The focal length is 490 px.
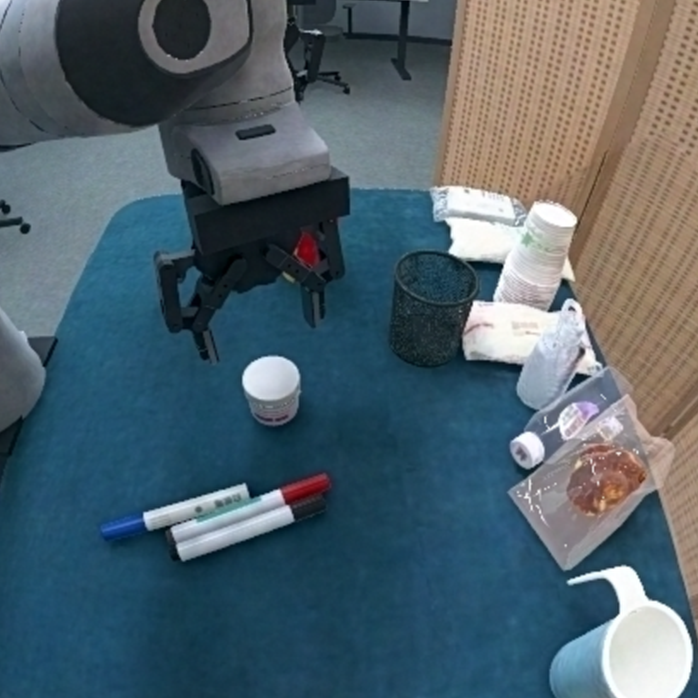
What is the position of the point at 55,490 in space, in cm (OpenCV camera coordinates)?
(-29.0, 13.4, 40.5)

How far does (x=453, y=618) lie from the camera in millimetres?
353

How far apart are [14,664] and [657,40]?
1313mm

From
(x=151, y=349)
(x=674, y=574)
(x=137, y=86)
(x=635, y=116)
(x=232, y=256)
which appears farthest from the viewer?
(x=635, y=116)

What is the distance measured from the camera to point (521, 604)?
36.1 centimetres

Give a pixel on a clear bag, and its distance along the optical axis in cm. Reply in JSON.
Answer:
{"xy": [569, 511], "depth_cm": 38.1}

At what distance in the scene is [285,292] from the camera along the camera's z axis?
0.606 metres

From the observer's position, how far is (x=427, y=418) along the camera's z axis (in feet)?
1.601

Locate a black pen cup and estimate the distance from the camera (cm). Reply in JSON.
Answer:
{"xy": [437, 342], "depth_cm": 50.2}

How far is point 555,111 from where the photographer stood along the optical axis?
99.0 centimetres

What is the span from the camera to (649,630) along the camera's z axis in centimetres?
27.4

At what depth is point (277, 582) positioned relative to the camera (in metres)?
0.367

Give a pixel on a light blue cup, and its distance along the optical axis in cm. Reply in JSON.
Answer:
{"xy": [651, 663], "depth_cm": 26.6}

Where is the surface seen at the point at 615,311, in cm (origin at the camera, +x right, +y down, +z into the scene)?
(68.9, -11.2, 113.7)

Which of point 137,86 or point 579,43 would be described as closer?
point 137,86

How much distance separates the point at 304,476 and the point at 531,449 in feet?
0.699

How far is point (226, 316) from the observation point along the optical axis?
1.882 feet

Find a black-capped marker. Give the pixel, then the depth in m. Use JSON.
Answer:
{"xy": [258, 524], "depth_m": 0.385}

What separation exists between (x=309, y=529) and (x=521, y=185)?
1.101 m

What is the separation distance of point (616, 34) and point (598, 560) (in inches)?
38.19

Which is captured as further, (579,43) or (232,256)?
(579,43)
